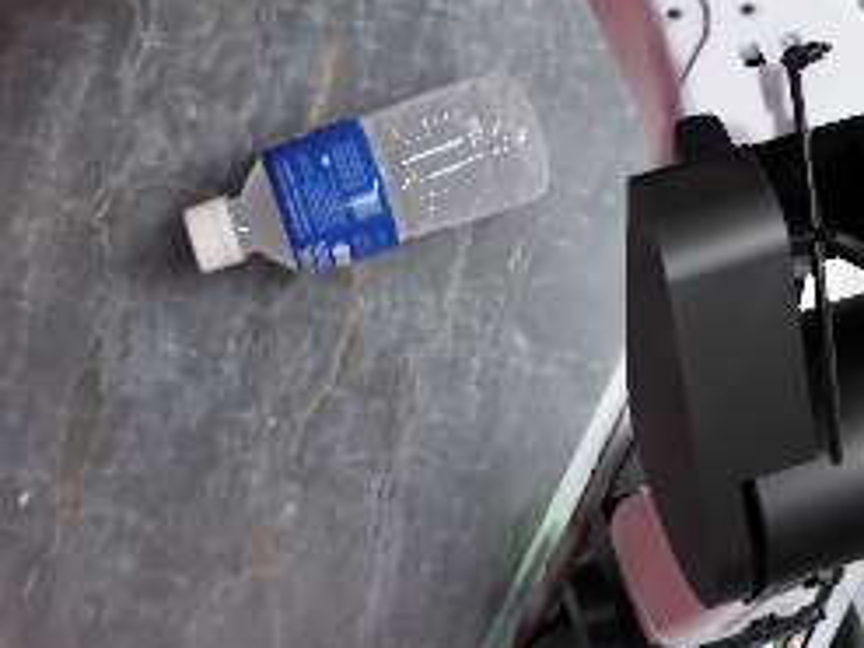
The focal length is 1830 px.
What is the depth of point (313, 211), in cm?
79.2
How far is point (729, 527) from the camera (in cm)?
42.8
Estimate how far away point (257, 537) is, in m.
0.83
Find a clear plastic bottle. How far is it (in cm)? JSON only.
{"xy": [435, 166], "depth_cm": 80.1}
